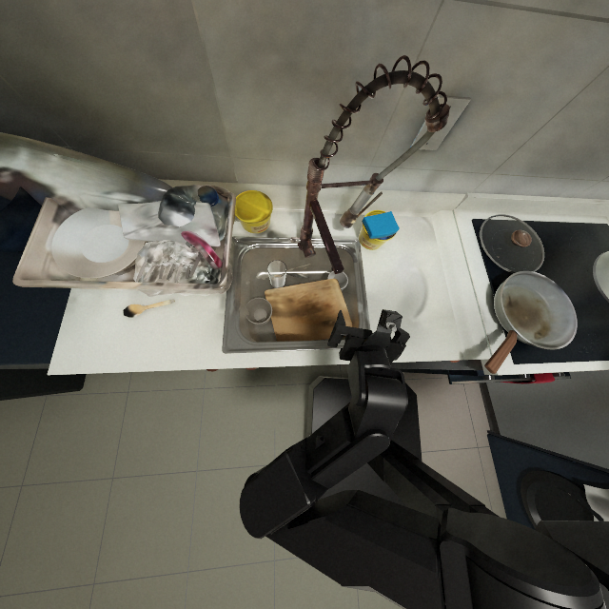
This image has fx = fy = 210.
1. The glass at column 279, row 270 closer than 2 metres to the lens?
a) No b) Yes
b
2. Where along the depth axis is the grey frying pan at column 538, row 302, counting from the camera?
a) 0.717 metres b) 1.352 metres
a
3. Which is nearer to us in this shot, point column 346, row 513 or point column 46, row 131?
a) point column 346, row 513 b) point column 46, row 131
a
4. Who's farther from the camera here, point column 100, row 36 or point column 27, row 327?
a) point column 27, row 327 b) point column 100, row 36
a
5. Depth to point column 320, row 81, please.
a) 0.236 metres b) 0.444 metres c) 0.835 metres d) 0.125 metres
b
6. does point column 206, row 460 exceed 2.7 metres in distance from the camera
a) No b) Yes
a
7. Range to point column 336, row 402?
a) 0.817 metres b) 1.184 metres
b
